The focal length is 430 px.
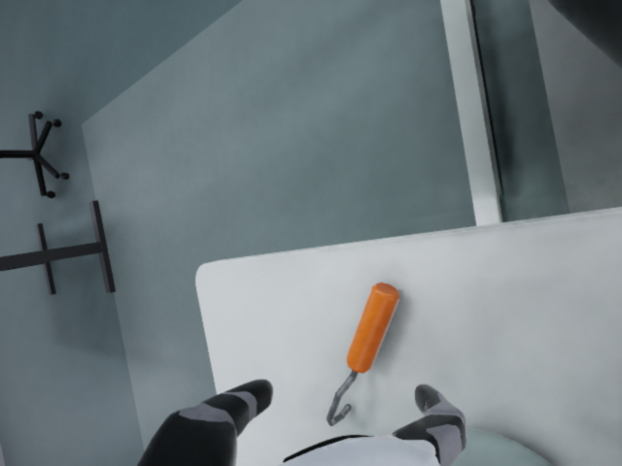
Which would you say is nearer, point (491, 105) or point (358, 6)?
point (491, 105)

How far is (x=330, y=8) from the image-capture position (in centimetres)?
137.6

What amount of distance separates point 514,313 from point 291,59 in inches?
55.46

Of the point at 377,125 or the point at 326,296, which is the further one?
the point at 377,125

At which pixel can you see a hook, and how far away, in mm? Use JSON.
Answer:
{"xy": [362, 343], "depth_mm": 353}

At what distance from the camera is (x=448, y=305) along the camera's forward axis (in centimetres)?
32.4

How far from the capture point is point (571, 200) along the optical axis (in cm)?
95.2

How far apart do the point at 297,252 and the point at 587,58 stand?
0.84m

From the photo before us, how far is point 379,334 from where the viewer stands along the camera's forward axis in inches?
13.71

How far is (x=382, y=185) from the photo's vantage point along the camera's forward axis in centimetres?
134.2

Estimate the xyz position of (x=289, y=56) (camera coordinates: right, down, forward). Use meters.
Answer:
(-0.077, -0.619, 1.523)

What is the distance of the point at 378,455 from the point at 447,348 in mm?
235

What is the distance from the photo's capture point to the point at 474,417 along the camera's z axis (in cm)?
32.3

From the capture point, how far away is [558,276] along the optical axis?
27.1 cm

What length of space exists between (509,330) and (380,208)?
3.527 feet

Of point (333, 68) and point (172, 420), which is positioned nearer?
point (172, 420)

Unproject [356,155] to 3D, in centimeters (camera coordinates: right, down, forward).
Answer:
(14.5, -24.8, 139.2)

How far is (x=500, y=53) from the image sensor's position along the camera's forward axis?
106.3 centimetres
